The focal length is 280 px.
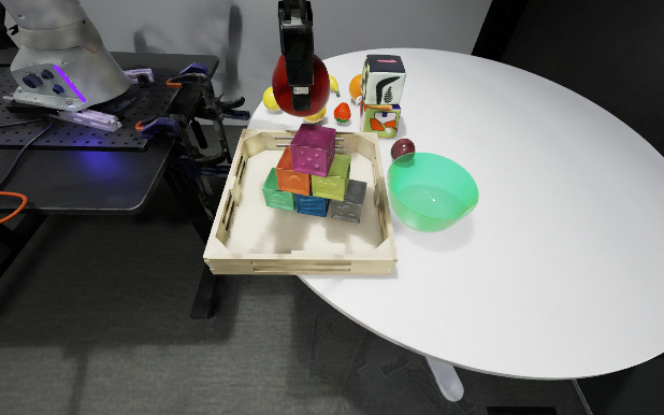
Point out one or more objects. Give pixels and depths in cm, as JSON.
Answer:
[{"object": "green bowl", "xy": [443, 199], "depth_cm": 54.1}, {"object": "printed cube", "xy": [379, 90], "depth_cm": 57.6}, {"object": "gray block", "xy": [343, 211], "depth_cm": 49.5}, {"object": "pink block", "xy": [306, 148], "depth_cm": 39.7}]

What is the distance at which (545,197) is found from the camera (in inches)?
22.58

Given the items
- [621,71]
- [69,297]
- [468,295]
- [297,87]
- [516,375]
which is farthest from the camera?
[69,297]

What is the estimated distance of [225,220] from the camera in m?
0.471

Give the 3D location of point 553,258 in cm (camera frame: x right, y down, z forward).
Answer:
(38.5, 8.8, 48.5)

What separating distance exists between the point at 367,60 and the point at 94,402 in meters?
1.318

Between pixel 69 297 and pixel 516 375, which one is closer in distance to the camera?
pixel 516 375

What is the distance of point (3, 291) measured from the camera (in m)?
1.152

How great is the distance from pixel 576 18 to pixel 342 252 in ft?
4.420

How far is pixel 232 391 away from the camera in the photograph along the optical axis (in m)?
0.974

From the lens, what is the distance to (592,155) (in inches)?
26.07

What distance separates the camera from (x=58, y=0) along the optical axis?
0.501 metres

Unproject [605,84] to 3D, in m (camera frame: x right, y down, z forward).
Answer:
(0.928, -0.418, 0.941)

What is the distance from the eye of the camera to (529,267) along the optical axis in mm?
474

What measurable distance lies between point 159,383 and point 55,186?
2.594 feet

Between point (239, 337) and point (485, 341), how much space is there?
93.6cm

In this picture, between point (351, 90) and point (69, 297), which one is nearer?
point (351, 90)

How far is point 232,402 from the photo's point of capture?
37.62 inches
